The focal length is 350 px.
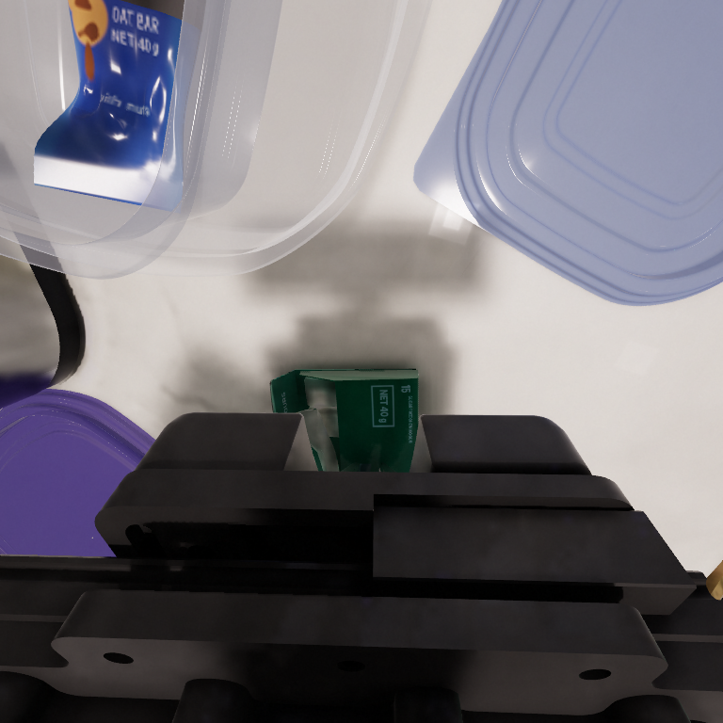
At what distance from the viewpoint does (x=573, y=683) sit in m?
0.030

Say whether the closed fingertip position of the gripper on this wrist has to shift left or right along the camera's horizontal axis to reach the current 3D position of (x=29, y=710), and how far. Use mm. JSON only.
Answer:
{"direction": "left", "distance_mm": 35}

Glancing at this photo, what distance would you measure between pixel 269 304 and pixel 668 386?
0.166m

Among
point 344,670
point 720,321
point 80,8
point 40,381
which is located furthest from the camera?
point 40,381

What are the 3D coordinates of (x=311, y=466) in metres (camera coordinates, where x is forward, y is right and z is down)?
(0.058, -0.008, 0.017)

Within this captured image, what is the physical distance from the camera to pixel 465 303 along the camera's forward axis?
14.1 cm

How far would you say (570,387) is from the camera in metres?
0.147

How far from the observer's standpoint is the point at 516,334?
0.467ft

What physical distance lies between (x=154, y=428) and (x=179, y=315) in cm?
6.6

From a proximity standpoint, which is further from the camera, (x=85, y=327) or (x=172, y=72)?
(x=85, y=327)

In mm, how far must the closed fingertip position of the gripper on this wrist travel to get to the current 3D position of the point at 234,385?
75

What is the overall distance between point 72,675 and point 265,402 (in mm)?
138

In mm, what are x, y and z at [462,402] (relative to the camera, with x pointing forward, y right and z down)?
(155, 45, 18)

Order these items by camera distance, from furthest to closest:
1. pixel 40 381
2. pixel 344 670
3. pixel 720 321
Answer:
1. pixel 40 381
2. pixel 720 321
3. pixel 344 670

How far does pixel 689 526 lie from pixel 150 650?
0.218 m

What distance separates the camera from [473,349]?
0.147 metres

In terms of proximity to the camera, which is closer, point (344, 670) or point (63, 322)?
point (344, 670)

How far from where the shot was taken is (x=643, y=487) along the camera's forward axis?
0.515 feet

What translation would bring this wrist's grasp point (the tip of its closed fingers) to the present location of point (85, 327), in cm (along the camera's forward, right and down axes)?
(1.0, -13.6, -6.6)

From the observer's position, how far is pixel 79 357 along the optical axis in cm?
17.6

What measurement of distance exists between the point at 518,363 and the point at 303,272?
0.317ft

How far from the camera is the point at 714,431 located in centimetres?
14.4

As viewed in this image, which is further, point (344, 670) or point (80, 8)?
point (80, 8)

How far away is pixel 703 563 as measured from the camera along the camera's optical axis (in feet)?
0.543

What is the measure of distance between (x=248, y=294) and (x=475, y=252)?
0.095 meters

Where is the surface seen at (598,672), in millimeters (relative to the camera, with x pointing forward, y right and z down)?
(30, 20, 26)
